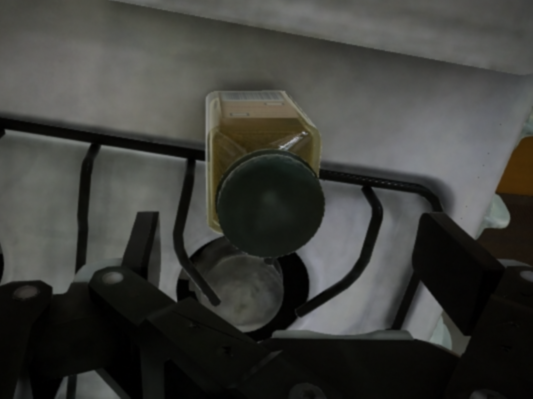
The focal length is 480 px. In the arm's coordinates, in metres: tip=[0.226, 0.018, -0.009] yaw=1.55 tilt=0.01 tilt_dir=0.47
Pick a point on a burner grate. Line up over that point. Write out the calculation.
Burner grate: pixel (145, 145)
Spot straight below the gripper: (276, 204)
Offset right in the picture ≈ -0.061 m
Offset up in the picture ≈ -0.012 m, ignoring height (the point only appears above the landing spot because of the viewpoint)
Picture right, in the arm's axes = (cos(yaw), sin(yaw)) = (cos(1.55), sin(1.55)) = (0.021, 1.000)
Picture up, in the arm's axes = (-sin(yaw), cos(yaw)) = (-1.000, 0.021)
Move = offset right × picture right + offset up × picture up = -0.061 × (0.021, 1.000) + (-0.012) × (-1.000, 0.021) = (0.011, -0.061) m
Goal = tip + move = (0.226, 0.018) + (0.011, -0.061) = (0.237, -0.043) m
Length of the move = √(0.011² + (-0.061)²) = 0.062 m
Already lined up (within 0.02 m)? 0.062 ≥ 0.02, so no
